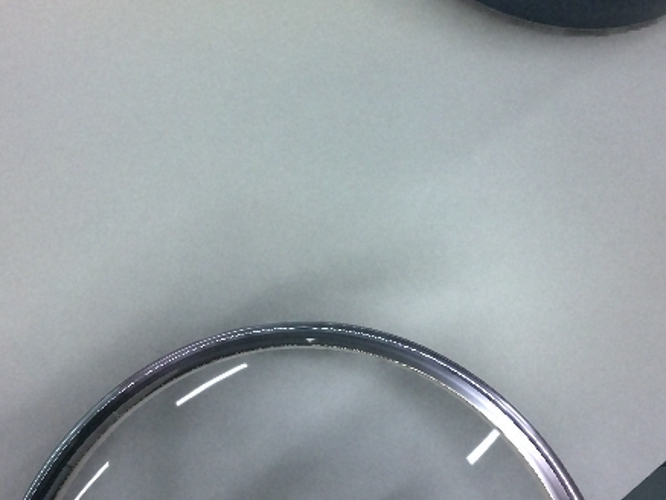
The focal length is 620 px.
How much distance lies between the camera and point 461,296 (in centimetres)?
22.9

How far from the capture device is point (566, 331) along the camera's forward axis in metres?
0.23

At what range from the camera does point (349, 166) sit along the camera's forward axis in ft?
0.77

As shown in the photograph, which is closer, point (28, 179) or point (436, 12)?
point (28, 179)

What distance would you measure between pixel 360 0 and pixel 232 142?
3.04 inches

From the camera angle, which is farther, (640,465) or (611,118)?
(611,118)

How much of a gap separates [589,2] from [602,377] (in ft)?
0.44

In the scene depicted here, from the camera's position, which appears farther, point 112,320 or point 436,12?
point 436,12

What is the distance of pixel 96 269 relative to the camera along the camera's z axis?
22.0 centimetres

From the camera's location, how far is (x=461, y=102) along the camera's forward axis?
0.24 metres

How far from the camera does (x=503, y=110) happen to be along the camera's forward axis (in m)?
0.24

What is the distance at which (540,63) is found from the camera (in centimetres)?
24.8

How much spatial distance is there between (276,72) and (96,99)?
0.07 meters

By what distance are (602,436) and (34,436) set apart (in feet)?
0.65

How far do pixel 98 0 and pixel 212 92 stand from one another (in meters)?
0.06

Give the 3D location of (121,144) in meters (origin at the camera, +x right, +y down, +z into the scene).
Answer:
(-0.079, -0.039, 0.229)

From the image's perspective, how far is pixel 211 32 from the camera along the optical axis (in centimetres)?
23.9

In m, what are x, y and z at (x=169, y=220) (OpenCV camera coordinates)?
(-0.060, -0.011, 0.226)

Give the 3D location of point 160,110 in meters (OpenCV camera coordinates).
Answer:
(-0.065, -0.053, 0.232)

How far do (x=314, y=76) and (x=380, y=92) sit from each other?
26mm

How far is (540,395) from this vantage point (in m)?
0.23
